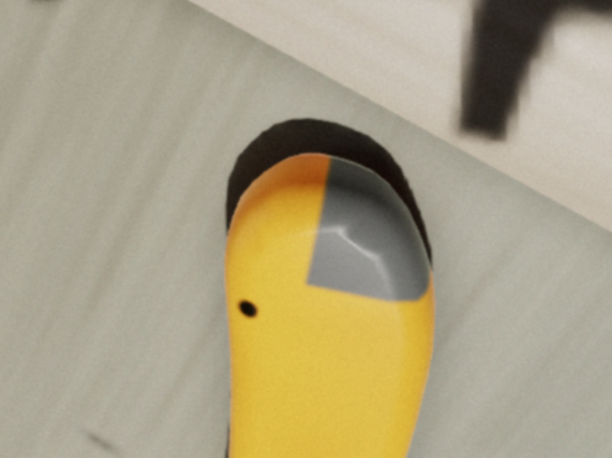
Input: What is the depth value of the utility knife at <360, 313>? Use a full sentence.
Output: The distance between the lens and the utility knife at <360, 313> is 23 centimeters.
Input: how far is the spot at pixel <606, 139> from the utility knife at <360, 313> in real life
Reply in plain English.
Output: Straight-line distance, the utility knife at <360, 313> to the spot at pixel <606, 139>: 5 centimeters.
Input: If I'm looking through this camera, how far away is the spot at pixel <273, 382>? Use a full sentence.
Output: The z-distance from the camera to the spot at pixel <273, 382> is 24 centimeters.
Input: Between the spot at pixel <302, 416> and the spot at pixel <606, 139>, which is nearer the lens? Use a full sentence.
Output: Between the spot at pixel <302, 416> and the spot at pixel <606, 139>, the nearer to the camera turns out to be the spot at pixel <606, 139>.
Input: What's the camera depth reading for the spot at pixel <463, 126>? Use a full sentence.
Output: The spot at pixel <463, 126> sits 21 centimeters from the camera.
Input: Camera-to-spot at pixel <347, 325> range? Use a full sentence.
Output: The spot at pixel <347, 325> has a depth from the camera of 23 centimeters.
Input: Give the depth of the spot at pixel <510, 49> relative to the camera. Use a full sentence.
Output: The spot at pixel <510, 49> lies at roughly 20 centimeters from the camera.
